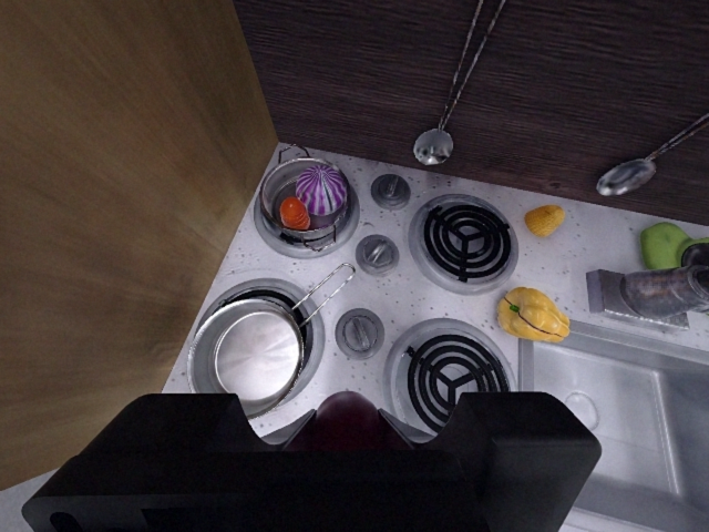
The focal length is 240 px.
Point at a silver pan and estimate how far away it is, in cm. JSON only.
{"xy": [227, 356], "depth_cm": 22.8}
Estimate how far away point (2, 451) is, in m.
0.13
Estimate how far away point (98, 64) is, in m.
0.13
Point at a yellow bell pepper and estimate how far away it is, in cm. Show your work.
Position in the image: (525, 303)
Opposite edges: (529, 338), (538, 290)
Size in the image = sqrt((538 - 529)^2 + (338 - 290)^2) = 49 px
True size ≈ 4.7 cm
Depth = focal length * true size / size in the image = 240 * 4.7 / 49 = 23.0 cm
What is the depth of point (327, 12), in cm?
19.9
